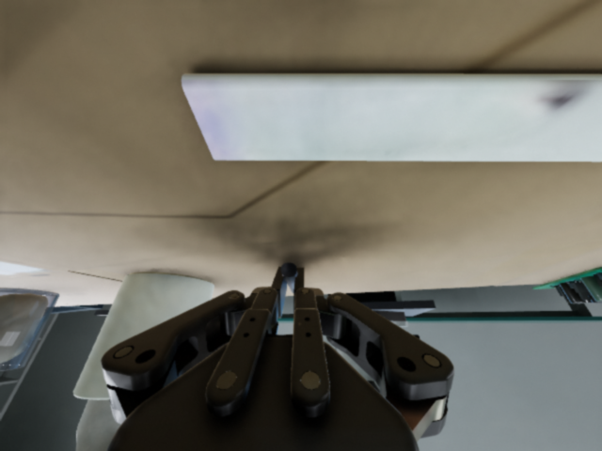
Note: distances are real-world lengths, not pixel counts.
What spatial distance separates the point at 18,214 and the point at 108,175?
0.070 meters

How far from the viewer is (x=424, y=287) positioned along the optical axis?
232mm

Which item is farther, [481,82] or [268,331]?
[268,331]

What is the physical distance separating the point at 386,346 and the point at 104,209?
132mm

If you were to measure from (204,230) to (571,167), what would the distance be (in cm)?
14.3

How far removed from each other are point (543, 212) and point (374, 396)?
0.104 meters

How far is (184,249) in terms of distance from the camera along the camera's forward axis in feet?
0.413

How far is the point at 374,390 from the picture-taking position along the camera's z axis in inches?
2.48

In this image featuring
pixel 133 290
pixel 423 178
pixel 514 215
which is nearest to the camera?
pixel 423 178

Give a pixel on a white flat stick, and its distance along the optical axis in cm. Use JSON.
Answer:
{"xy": [489, 104], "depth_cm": 3.9}

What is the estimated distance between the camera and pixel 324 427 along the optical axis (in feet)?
0.172

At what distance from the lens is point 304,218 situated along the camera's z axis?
3.51 inches

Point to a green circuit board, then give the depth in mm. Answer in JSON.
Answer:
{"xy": [577, 292], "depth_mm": 179}

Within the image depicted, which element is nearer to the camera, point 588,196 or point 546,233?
point 588,196

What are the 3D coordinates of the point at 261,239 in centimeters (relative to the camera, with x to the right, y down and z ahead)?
(-2.3, 0.8, 11.0)

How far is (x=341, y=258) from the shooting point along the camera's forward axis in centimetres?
14.0

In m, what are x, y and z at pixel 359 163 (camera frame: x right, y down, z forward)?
(0.018, -0.019, 0.059)

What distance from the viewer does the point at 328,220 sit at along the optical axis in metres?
0.091

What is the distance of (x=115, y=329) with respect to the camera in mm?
152
